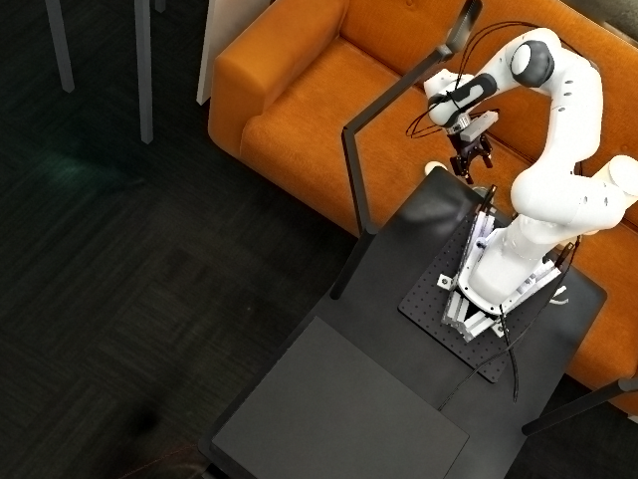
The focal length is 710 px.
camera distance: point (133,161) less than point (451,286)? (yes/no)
No.

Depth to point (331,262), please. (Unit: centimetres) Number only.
262

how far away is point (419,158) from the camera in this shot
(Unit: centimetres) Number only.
234

